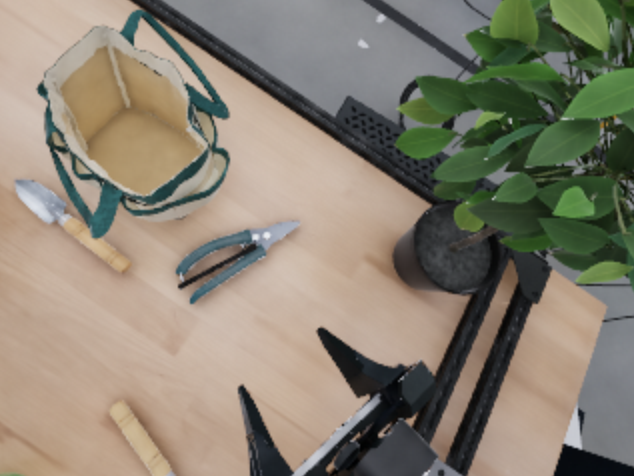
is the pruning shears at pixel (253,255) further away than 100 centimetres from cam
No

is the hand rake at pixel (149,455) further away than 30 centimetres from cam
Yes

is the spot at (363,11) further away than 400 centimetres from cam
No

